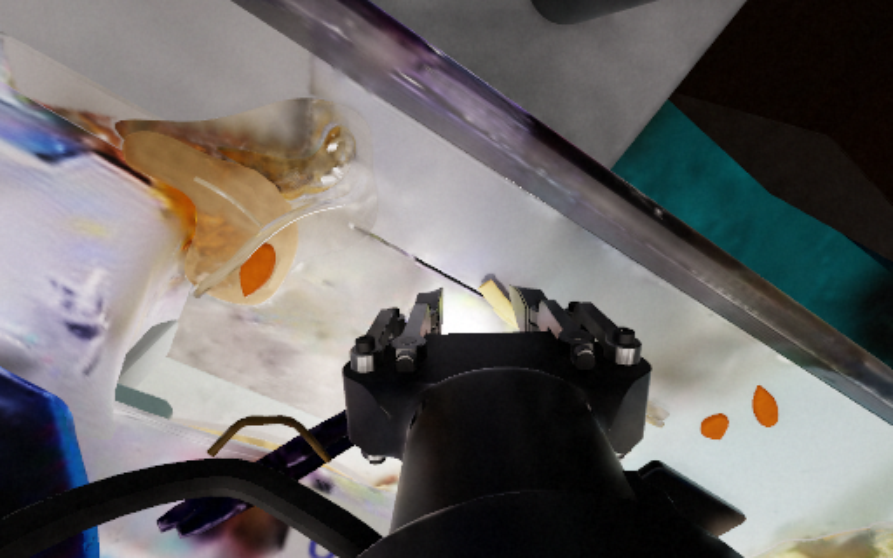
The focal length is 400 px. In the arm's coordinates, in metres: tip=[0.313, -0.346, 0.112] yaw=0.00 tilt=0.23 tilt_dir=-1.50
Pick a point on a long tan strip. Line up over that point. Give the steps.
Long tan strip: pixel (490, 295)
Where the gripper would land: (471, 253)
Gap right in the image ≈ 0.013 m
Gap up in the image ≈ -0.031 m
Image right, in the arm's axes = (cos(yaw), sin(yaw)) = (cos(0.00), sin(0.00)) = (1.000, 0.000)
Image up, in the arm's axes = (-sin(yaw), cos(yaw)) = (0.000, 1.000)
Move = gap right · image right + gap up · image up = 0.013 · (1.000, 0.000) + (-0.031) · (0.000, 1.000) = (0.013, -0.031) m
Target = tip + move = (0.313, -0.346) + (0.013, -0.031) = (0.326, -0.377) m
Length of the move = √(0.013² + (-0.031)²) = 0.034 m
Already lined up (within 0.02 m)? 0.034 ≥ 0.02, so no
